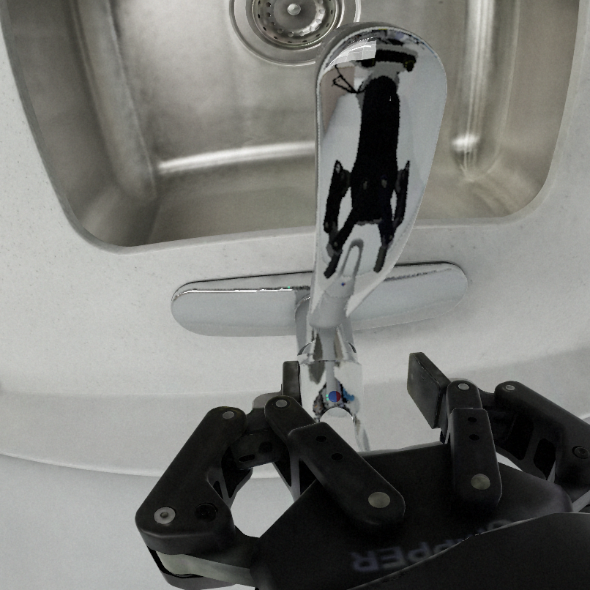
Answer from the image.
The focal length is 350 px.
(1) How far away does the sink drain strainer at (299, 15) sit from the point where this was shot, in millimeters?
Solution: Depth: 276 millimeters.
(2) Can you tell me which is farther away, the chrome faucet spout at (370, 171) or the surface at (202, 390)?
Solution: Probably the surface at (202, 390).
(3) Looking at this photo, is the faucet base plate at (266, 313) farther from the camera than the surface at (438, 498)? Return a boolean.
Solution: true
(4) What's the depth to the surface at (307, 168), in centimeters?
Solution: I'd say 34.6 centimeters.
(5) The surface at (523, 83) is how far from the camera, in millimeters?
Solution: 232 millimeters, roughly.
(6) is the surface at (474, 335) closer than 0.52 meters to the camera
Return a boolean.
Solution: true
